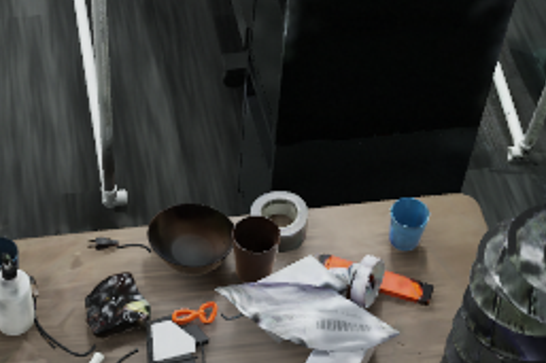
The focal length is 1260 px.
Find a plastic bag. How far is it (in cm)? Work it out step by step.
Location: (319, 321)
Opposite edges: (223, 286), (386, 341)
Size in pixels = √((386 − 223)² + (341 − 286)²) = 172 px
Physical size ≈ 31.1 cm
Distance from the camera = focal length × physical size / size in pixels = 1260 × 31.1 / 172 = 227.8 cm
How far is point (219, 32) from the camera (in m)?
3.954
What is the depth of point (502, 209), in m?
3.512
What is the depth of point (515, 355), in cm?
210.2
